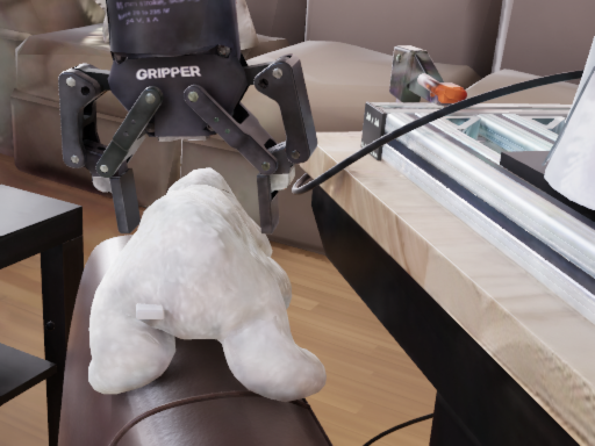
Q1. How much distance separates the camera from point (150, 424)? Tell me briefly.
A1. The camera depth at point (150, 424) is 17.2 inches.

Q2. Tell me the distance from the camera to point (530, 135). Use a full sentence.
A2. In this image, the depth of point (530, 135) is roughly 23.3 inches.

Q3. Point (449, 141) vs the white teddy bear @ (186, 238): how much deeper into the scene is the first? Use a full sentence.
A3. Relative to the camera, point (449, 141) is deeper than the white teddy bear @ (186, 238) by 3.9 inches.

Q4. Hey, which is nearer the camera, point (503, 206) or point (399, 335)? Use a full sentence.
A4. Of point (503, 206) and point (399, 335), the shallower in depth is point (503, 206).

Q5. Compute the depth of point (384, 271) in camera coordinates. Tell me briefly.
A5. The distance between the lens and point (384, 271) is 22.2 inches.

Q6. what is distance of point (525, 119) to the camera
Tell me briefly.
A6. From the lens, point (525, 119) is about 25.4 inches away.

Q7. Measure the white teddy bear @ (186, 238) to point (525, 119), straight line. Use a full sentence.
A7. The segment joining the white teddy bear @ (186, 238) and point (525, 119) has a length of 12.6 inches.

